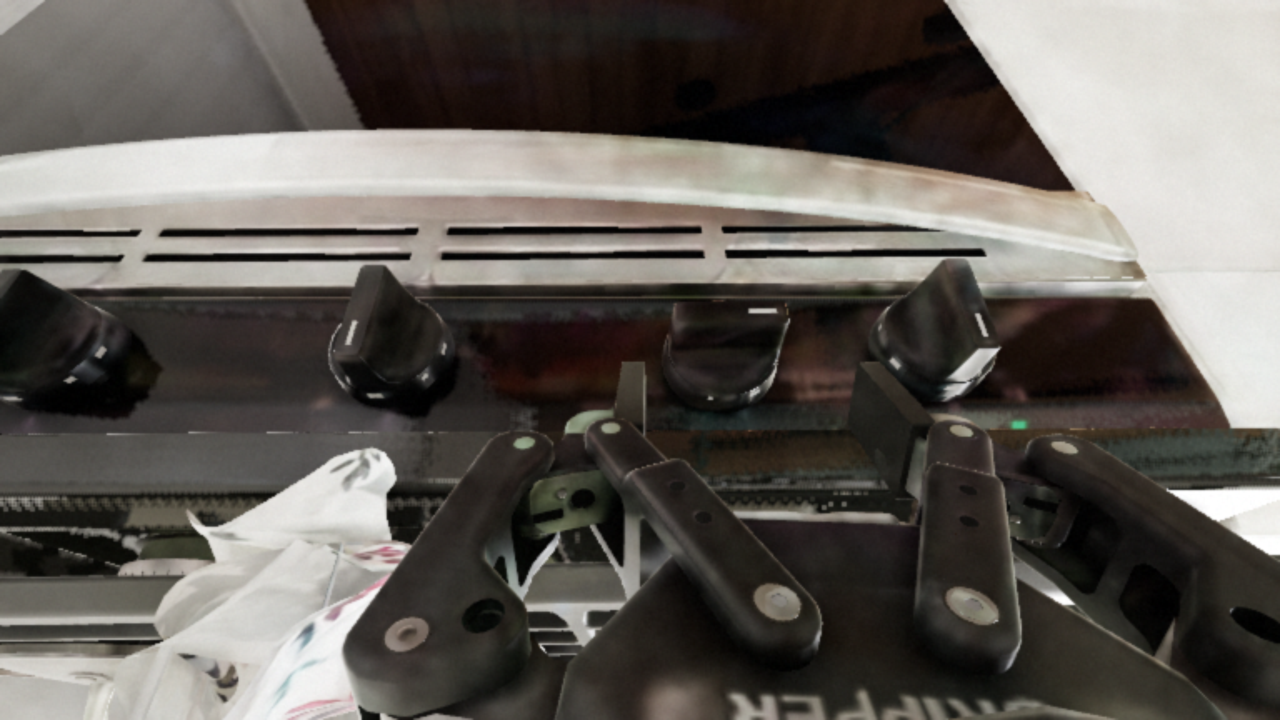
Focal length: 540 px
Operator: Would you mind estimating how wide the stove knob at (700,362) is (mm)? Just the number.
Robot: 51
